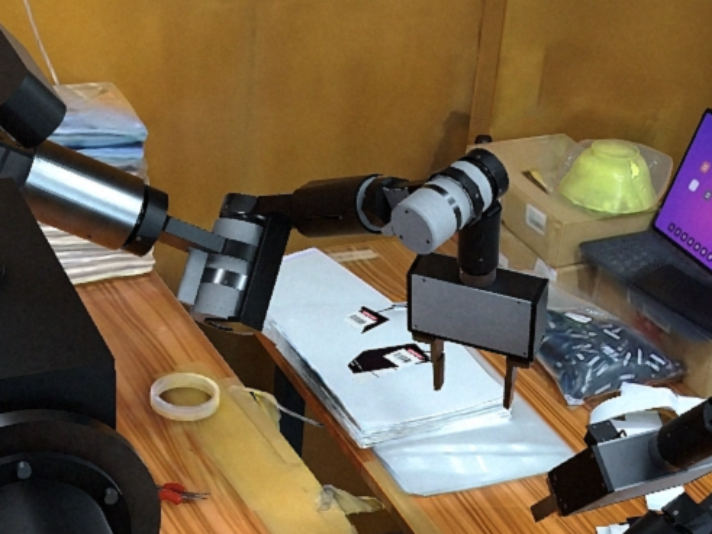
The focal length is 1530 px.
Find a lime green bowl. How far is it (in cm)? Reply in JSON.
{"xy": [643, 183], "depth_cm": 211.6}
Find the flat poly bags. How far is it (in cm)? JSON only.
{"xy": [463, 453], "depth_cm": 182.7}
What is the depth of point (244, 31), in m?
2.324
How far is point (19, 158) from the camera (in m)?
1.594
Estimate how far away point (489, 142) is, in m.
2.325
